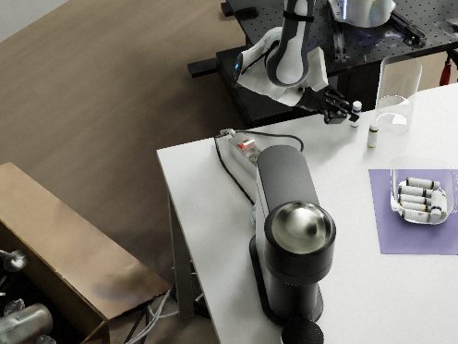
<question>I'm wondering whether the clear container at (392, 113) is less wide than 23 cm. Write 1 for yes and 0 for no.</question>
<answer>1</answer>
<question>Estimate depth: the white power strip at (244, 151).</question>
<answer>About 217 cm.</answer>
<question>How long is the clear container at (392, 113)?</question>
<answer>About 21 cm.</answer>
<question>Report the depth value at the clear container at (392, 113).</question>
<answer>About 219 cm.</answer>
